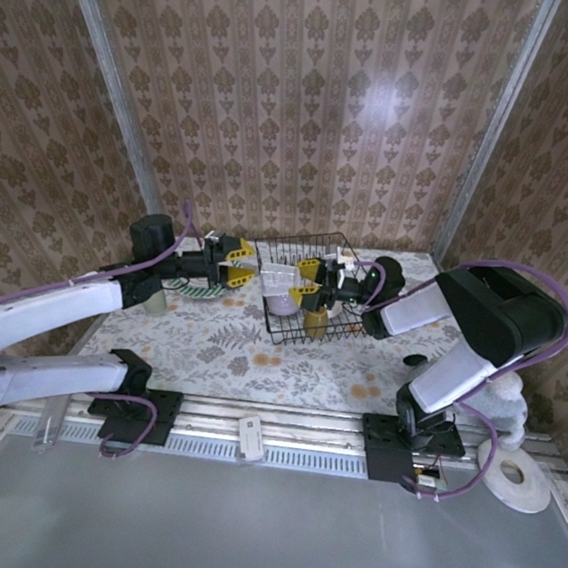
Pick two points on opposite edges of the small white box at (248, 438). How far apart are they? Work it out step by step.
Actual size ~ 4.8 cm
Opposite edges: (239, 440), (262, 437)
Size in pixels = sqrt((262 - 239)**2 + (440 - 437)**2) = 23 px
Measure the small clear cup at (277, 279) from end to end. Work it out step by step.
Actual size ~ 9.0 cm
Opposite edges: (260, 279), (299, 279)
Size in pixels = 299 - 260 = 39 px
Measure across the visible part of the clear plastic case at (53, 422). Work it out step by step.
Actual size ~ 5.3 cm
Opposite edges: (40, 417), (61, 426)
Size in pixels = sqrt((61 - 40)**2 + (426 - 417)**2) = 23 px
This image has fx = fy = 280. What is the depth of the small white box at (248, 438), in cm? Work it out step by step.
Depth = focal length * actual size / size in pixels = 280 * 4.8 / 23 = 58.4 cm
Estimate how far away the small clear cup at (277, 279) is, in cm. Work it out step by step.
Depth = focal length * actual size / size in pixels = 280 * 9.0 / 39 = 64.6 cm
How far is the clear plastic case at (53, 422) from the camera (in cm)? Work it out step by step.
Depth = focal length * actual size / size in pixels = 280 * 5.3 / 23 = 64.5 cm
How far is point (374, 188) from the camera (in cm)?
105.8
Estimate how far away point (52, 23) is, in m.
0.70
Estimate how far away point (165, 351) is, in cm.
77.8
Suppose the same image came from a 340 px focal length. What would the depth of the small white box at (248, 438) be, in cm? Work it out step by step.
Depth = focal length * actual size / size in pixels = 340 * 4.8 / 23 = 71.0 cm
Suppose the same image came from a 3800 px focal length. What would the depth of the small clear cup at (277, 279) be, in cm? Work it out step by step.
Depth = focal length * actual size / size in pixels = 3800 * 9.0 / 39 = 876.9 cm
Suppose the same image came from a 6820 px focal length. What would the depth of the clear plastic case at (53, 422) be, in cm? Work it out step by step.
Depth = focal length * actual size / size in pixels = 6820 * 5.3 / 23 = 1571.6 cm
